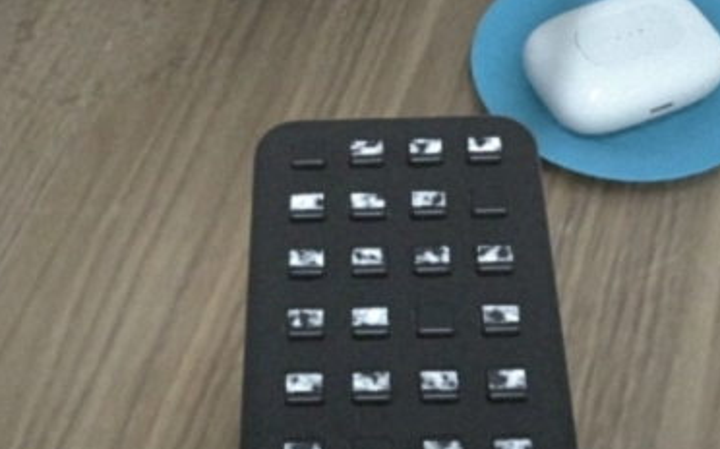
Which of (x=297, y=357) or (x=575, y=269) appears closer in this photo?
(x=297, y=357)

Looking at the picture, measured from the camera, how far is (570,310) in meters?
0.32

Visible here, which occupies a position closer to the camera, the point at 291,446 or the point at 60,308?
the point at 291,446

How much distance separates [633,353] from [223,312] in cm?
11.7

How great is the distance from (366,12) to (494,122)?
199 mm

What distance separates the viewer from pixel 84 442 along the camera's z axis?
300mm

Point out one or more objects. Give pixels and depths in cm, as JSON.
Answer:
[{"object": "black remote", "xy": [376, 227], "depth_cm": 18.9}]

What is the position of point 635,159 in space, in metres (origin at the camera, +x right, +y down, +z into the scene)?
(0.083, -0.019, 0.337)

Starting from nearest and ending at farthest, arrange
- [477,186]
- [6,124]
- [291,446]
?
[291,446] < [477,186] < [6,124]

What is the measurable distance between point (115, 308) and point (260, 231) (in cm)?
14.7

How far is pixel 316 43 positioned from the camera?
1.259 feet

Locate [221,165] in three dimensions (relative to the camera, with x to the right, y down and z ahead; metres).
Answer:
(-0.044, -0.019, 0.354)

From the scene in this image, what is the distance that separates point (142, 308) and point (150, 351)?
0.048 ft

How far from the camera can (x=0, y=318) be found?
32.3 centimetres

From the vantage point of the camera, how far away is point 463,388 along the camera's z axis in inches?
6.76

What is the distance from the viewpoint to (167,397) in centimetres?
30.7

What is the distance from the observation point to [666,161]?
0.34 metres

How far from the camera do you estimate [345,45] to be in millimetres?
383
